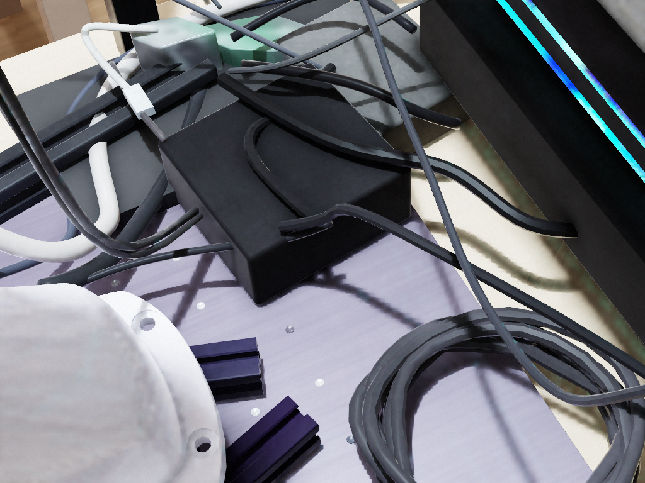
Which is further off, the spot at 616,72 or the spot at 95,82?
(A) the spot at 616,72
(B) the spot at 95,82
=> B
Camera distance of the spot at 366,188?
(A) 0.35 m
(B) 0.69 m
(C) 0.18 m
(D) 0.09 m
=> B
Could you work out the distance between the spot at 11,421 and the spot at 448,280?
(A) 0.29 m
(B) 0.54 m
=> A
